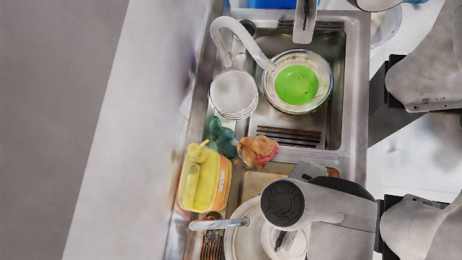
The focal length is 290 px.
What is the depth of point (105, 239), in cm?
47.7
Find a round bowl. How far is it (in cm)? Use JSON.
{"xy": [319, 63], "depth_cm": 101.7}
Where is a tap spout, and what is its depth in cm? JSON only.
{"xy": [211, 217], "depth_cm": 79.7}
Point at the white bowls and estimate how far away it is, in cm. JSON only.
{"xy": [227, 87], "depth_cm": 87.1}
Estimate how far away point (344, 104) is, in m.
0.878
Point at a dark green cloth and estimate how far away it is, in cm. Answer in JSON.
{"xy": [231, 153], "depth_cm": 88.6}
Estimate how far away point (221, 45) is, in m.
0.789
